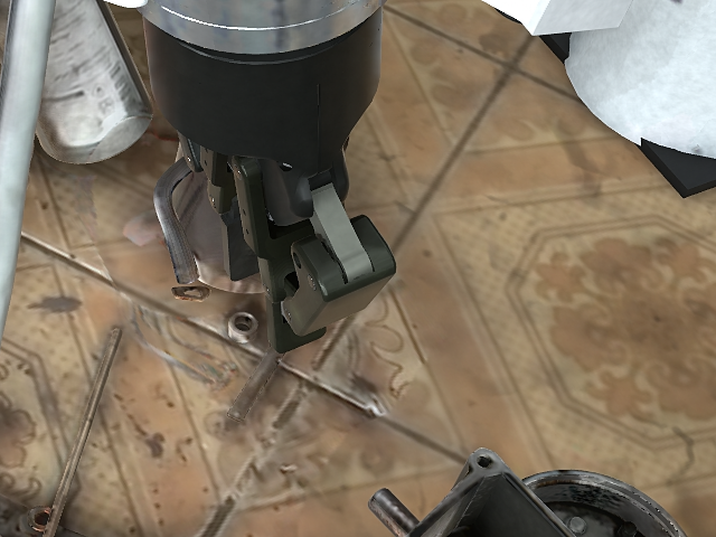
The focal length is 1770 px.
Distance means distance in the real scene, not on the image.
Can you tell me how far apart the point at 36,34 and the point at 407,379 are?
0.309 meters

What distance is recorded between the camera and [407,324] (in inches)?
37.79

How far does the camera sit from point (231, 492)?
0.865m

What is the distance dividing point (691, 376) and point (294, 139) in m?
0.488

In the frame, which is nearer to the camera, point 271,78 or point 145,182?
point 271,78

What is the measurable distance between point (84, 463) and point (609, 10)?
416 mm

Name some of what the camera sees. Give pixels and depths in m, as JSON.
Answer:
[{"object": "long thin metal rod", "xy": [94, 402], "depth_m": 0.871}, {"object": "metal ring", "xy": [253, 324], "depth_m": 0.927}]

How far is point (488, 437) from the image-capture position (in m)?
0.922

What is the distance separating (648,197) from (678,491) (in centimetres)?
21.3

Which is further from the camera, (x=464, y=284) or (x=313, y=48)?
(x=464, y=284)

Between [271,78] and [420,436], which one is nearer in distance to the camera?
[271,78]

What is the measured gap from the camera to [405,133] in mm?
1057

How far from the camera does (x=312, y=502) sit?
871mm

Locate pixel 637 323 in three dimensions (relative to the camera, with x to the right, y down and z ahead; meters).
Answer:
(0.157, 0.031, 0.998)

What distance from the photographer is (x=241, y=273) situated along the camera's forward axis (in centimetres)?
68.4

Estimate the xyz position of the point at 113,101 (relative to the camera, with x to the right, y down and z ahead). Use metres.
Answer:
(-0.131, -0.089, 0.947)

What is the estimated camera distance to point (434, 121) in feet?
3.509

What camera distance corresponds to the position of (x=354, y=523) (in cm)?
86.9
